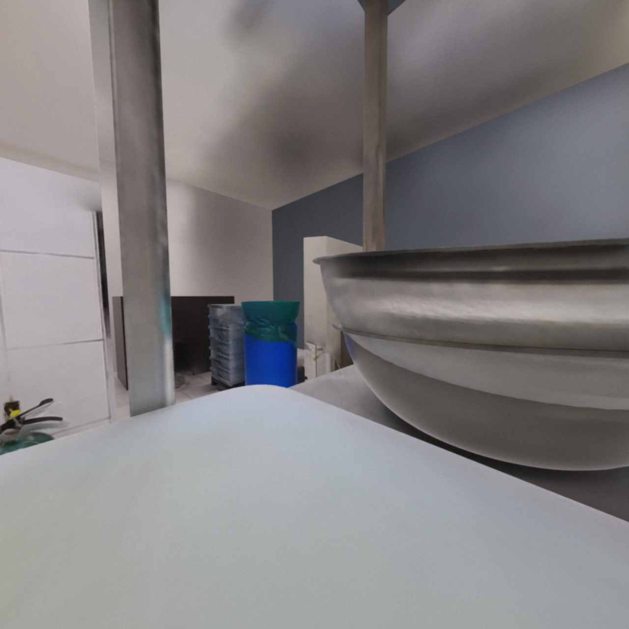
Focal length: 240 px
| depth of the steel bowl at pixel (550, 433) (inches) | 3.7 |
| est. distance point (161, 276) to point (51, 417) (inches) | 40.7 |
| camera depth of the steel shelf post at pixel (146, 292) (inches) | 4.8 |
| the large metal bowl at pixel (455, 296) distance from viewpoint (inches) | 3.5 |
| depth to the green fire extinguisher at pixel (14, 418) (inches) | 27.2 |
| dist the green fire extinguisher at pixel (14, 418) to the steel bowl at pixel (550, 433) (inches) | 45.4 |
